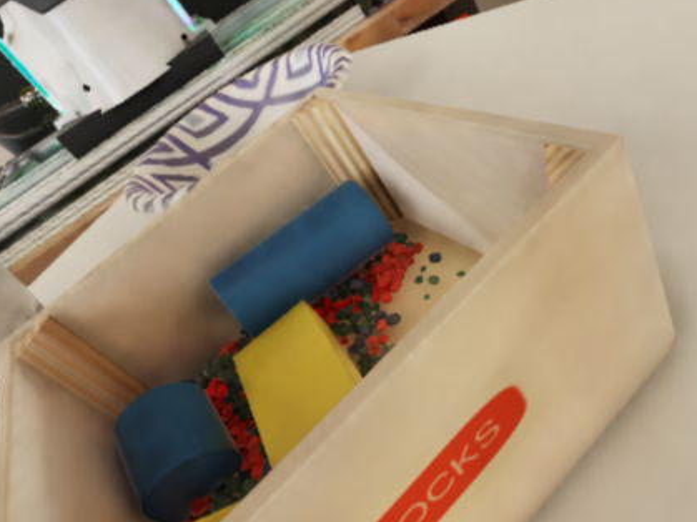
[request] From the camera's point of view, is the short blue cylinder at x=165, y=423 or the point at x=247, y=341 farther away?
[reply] The point at x=247, y=341
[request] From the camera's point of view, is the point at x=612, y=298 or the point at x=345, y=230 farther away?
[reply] The point at x=345, y=230
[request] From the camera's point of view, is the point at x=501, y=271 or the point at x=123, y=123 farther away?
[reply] The point at x=123, y=123
